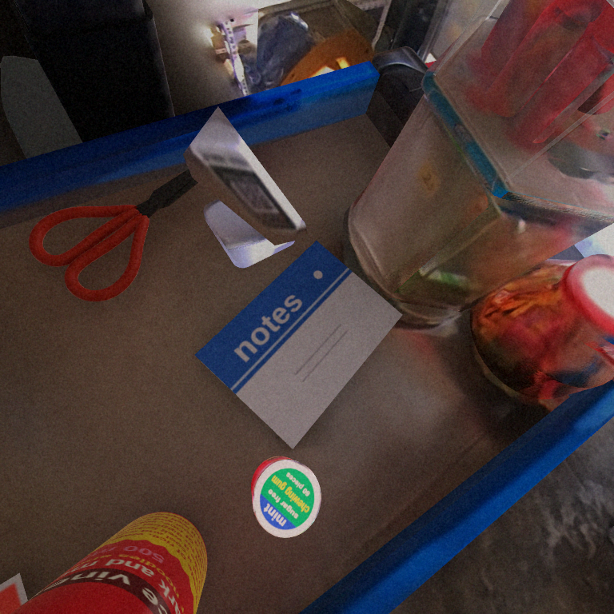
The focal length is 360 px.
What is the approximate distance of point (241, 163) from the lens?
31.5 cm

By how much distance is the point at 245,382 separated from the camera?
0.358 metres

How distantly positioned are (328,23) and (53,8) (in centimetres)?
120.2

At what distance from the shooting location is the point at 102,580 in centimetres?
16.1

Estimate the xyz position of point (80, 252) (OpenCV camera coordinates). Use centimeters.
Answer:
(-23.5, -5.7, 37.1)

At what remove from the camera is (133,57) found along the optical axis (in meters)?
0.510

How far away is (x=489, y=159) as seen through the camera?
0.866 ft

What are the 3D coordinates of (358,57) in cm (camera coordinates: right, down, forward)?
(19.4, -93.6, 134.4)

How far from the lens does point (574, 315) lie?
0.312m

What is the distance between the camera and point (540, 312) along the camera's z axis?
335 millimetres

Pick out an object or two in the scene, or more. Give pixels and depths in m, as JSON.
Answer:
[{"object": "white stand", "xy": [225, 157], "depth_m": 0.299}, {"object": "chewing gum tub", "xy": [281, 502], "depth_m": 0.263}, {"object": "orange scissors", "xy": [137, 217], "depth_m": 0.392}, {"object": "jar", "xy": [526, 340], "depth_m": 0.344}]

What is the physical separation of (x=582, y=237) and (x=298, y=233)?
10.33 inches

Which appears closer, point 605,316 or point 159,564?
point 159,564

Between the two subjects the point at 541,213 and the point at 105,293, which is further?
the point at 105,293

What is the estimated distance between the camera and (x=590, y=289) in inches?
12.38

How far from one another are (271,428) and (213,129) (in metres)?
0.269

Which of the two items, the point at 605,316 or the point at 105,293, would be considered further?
the point at 105,293

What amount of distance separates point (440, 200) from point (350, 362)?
0.183 m
